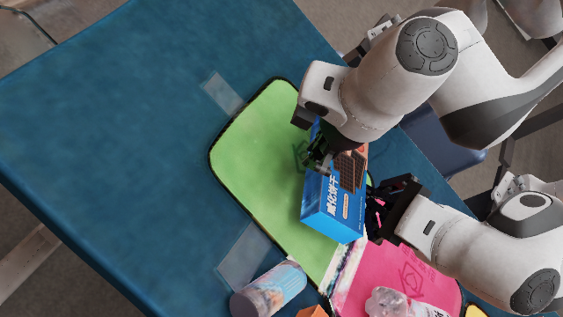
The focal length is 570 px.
Give the range difference of pixel [281, 176] relative to the jar at [285, 284].
Answer:
~15.5cm
What's the camera depth reading for pixel [475, 212]?
Answer:
~143.0cm
In this picture, how far from the camera is pixel [447, 67]?
Answer:
~61.4cm
